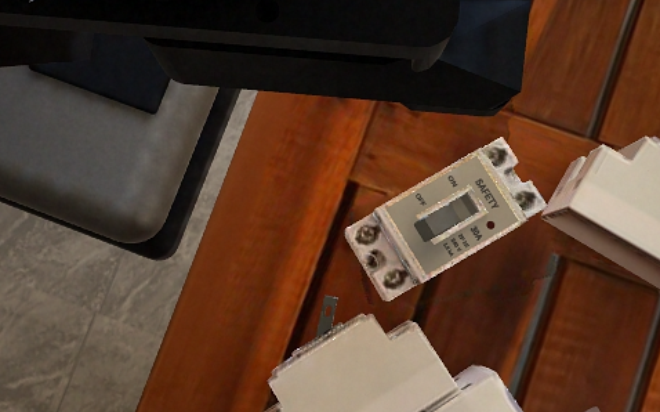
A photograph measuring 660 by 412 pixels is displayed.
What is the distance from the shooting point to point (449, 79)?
0.436 ft

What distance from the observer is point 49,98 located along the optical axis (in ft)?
2.418

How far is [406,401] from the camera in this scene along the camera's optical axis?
0.286 m

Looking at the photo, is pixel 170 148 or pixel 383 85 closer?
pixel 383 85

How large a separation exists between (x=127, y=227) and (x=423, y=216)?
20.17 inches

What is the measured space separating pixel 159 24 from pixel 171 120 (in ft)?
2.116

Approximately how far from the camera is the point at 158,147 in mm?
734

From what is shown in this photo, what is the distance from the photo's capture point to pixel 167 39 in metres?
0.119

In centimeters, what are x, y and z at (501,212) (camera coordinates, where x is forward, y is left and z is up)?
(28.4, -6.9, -0.3)

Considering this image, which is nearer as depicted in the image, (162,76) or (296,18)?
(296,18)

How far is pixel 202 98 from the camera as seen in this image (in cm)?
76.2

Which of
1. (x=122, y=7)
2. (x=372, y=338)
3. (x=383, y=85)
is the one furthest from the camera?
(x=372, y=338)

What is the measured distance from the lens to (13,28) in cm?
16.7

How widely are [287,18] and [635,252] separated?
233 mm

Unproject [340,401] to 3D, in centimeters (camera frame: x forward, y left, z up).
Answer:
(28.5, -0.4, -8.0)

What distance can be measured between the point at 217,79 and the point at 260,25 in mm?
27

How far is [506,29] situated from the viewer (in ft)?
0.435
